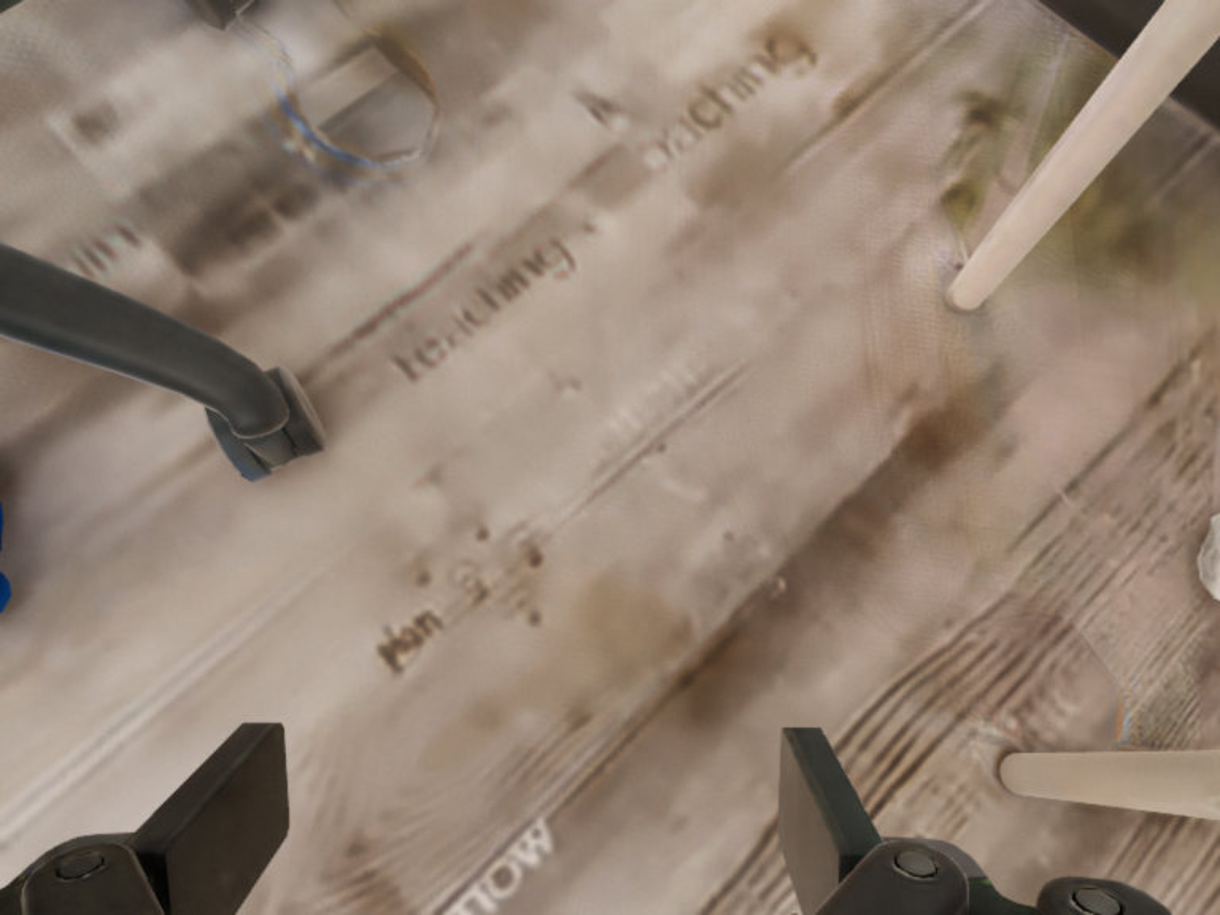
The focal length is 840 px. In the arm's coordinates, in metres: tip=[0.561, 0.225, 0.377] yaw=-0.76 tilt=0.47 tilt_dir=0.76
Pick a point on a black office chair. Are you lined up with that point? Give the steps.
Black office chair: pixel (91, 318)
Going straight down, the gripper lands at: (575, 738)
Offset right in the picture ≈ -0.254 m
Offset up in the picture ≈ 0.207 m
Picture right, in the arm's axes = (cos(yaw), sin(yaw)) = (cos(-0.76), sin(-0.76)) = (0.725, -0.689)
Picture up, in the arm's axes = (-sin(yaw), cos(yaw)) = (0.689, 0.725)
Move = offset right × picture right + offset up × picture up = -0.254 × (0.725, -0.689) + 0.207 × (0.689, 0.725) = (-0.042, 0.325) m
New position = tip + move = (0.561, 0.225) + (-0.042, 0.325) = (0.519, 0.550) m
Length of the move = √((-0.042)² + 0.325²) = 0.328 m
Lined up (within 0.02 m)? 0.328 ≥ 0.02, so no
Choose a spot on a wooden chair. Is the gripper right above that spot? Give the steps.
Wooden chair: pixel (1154, 51)
Going straight down, the gripper lands at: (575, 738)
Offset right in the picture ≈ 0.250 m
Offset up in the picture ≈ 0.284 m
Picture right, in the arm's axes = (cos(yaw), sin(yaw)) = (cos(-0.76), sin(-0.76)) = (0.725, -0.689)
Picture up, in the arm's axes = (-sin(yaw), cos(yaw)) = (0.689, 0.725)
Move = offset right × picture right + offset up × picture up = 0.250 × (0.725, -0.689) + 0.284 × (0.689, 0.725) = (0.377, 0.034) m
New position = tip + move = (0.561, 0.225) + (0.377, 0.034) = (0.938, 0.259) m
Length of the move = √(0.377² + 0.034²) = 0.379 m
Lined up (within 0.02 m)? 0.379 ≥ 0.02, so no
